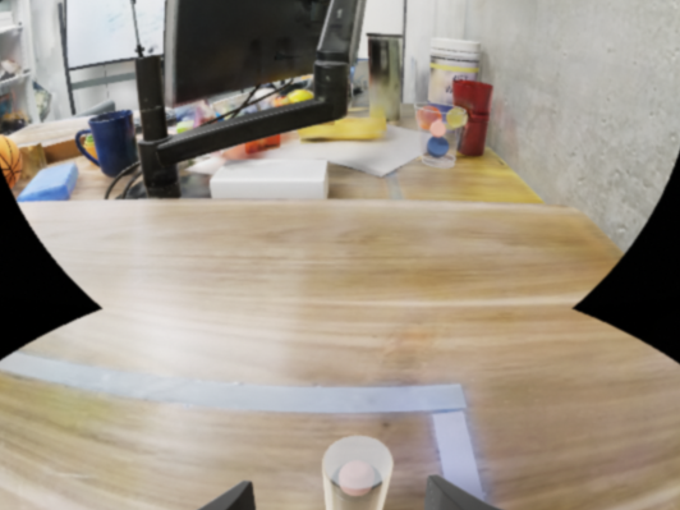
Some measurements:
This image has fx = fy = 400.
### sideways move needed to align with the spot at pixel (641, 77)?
right 31.2 cm

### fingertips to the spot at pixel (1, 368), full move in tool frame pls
left 23.3 cm; down 1.8 cm; forward 8.9 cm

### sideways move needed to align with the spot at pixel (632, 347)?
right 21.1 cm

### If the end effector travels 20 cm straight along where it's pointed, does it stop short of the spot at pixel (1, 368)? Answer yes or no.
no

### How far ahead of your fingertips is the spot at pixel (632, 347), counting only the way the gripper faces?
11.7 cm

